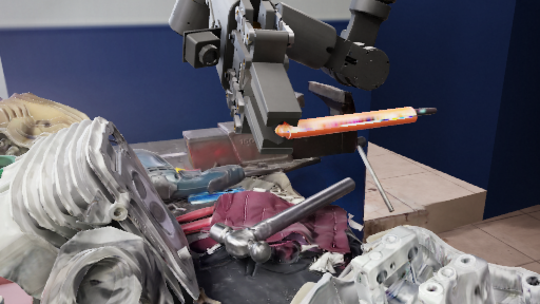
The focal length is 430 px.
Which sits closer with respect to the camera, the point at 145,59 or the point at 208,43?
the point at 208,43

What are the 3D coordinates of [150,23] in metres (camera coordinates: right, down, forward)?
(-0.457, -0.489, 1.659)

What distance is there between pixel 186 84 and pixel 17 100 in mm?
1110

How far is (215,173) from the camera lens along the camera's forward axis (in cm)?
72.5

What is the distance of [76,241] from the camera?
360 mm

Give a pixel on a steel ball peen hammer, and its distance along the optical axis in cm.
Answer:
(303, 209), 60.9 cm

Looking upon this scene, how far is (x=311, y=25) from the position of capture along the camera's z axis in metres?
0.600

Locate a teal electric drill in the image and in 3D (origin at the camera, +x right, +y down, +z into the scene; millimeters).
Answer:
[197,182], at (-118, 49, 707)

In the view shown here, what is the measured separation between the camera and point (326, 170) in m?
2.205

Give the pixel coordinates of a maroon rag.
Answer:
(323, 229)

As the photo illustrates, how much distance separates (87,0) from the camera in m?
1.548

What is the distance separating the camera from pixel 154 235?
0.405 metres

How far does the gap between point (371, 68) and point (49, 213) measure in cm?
50.2

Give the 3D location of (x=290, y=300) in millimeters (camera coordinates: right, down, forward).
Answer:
(23, 162, 476)

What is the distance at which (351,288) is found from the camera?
0.409 m

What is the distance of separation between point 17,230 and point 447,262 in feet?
1.177

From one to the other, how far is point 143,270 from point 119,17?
4.748 ft

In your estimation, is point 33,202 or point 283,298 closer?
point 33,202

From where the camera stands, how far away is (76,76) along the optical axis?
1601mm

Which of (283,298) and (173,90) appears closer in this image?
(283,298)
